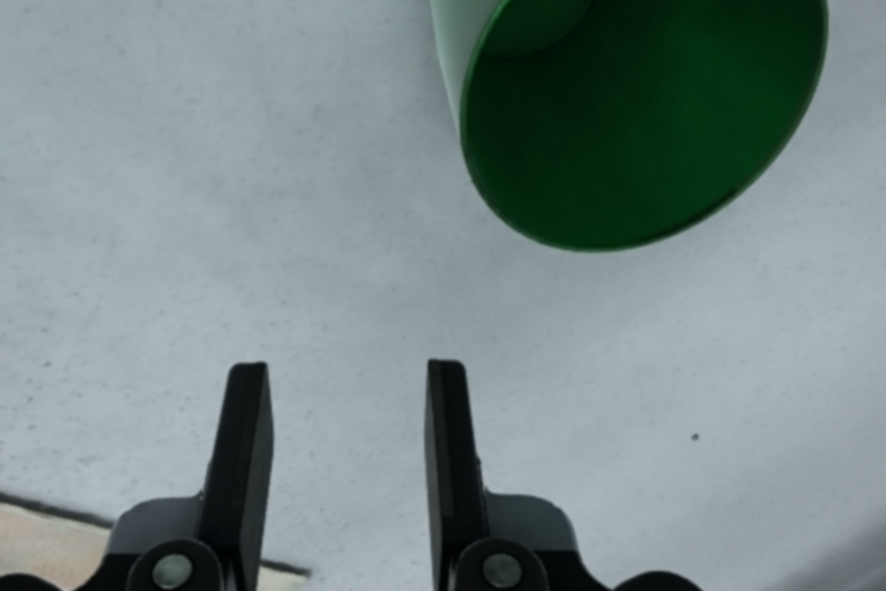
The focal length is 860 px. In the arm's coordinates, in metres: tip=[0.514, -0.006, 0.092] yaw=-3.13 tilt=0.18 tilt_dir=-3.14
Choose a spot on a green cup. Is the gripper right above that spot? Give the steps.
Green cup: at (544, 36)
Where the gripper would land: (280, 103)
Offset right in the image ≈ 0.078 m
Offset up in the image ≈ 0.016 m
Image right, in the arm's axes = (cos(yaw), sin(yaw)) = (cos(-3.13), sin(-3.13)) = (-1.000, -0.012)
Image up, in the arm's axes = (-sin(yaw), cos(yaw)) = (0.012, -1.000)
Move = offset right × image right + offset up × image up = 0.078 × (-1.000, -0.012) + 0.016 × (0.012, -1.000) = (-0.078, -0.017) m
New position = tip + move = (0.514, -0.006) + (-0.078, -0.017) = (0.436, -0.023) m
Length of the move = √((-0.078)² + (-0.017)²) = 0.080 m
Lined up (within 0.02 m)? 0.080 ≥ 0.02, so no
